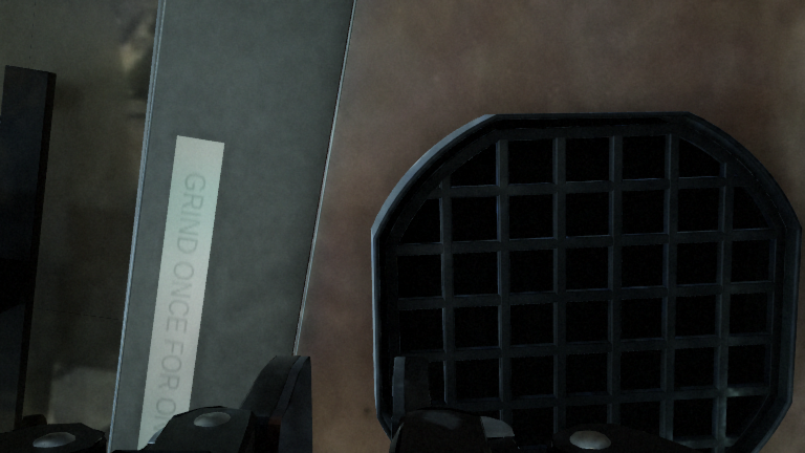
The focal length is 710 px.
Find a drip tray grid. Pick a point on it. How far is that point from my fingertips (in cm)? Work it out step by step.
Where the fingertips would meet: pixel (352, 410), depth: about 13.7 cm
Drip tray grid: pixel (504, 298), depth: about 17.8 cm
Forward = object depth - fingertip depth = 17.8 - 13.7 = 4.1 cm
Right of the fingertips: about 3.5 cm
Down from the fingertips: about -1.8 cm
Total distance = sqrt(forward^2 + right^2 + down^2) = sqrt(4.1^2 + 3.5^2 + (-1.8)^2) = 5.7 cm
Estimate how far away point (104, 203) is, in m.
1.053
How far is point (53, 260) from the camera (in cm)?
106.0
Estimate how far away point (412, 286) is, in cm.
18.9
